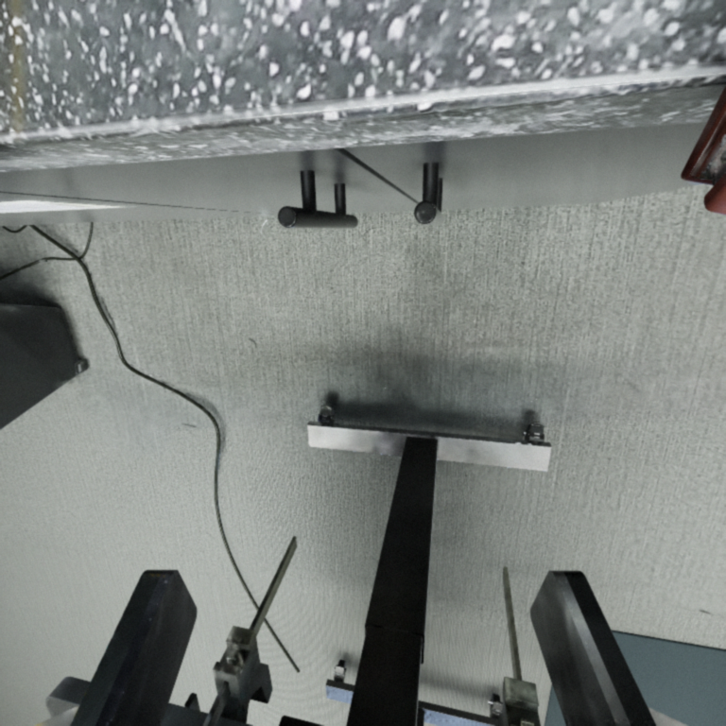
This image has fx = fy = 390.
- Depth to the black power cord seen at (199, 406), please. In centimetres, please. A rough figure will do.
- The black power cord seen at (199, 406) sits about 118 centimeters away.
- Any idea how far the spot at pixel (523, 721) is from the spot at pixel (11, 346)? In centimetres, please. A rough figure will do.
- About 136 centimeters apart.
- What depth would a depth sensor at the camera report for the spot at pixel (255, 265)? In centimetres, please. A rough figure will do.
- The camera is 102 centimeters from the spot at pixel (255, 265).
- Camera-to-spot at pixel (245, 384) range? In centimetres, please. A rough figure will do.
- About 114 centimeters from the camera.
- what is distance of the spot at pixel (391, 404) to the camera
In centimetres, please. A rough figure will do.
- 106 centimeters, roughly.
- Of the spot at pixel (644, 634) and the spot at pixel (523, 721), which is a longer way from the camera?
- It's the spot at pixel (644, 634).
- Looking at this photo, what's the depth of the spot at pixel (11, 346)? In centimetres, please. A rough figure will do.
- Around 106 centimeters.
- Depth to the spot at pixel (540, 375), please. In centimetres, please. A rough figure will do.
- It's 95 centimeters away.
